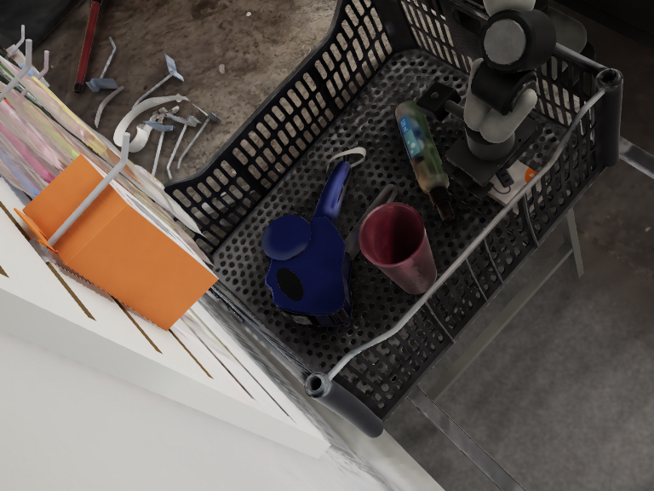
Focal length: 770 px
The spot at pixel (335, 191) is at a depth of 108.9 centimeters.
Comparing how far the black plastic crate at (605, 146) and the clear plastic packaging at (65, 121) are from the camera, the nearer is the clear plastic packaging.
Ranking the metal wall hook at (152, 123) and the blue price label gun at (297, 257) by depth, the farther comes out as the metal wall hook.
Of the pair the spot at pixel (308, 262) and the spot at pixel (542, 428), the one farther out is the spot at pixel (542, 428).
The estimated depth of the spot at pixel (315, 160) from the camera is 116.1 centimeters.
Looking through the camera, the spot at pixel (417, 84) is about 114.9 centimeters away.
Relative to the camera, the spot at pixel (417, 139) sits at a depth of 107.1 centimeters.
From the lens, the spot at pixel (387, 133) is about 113.4 centimeters away.
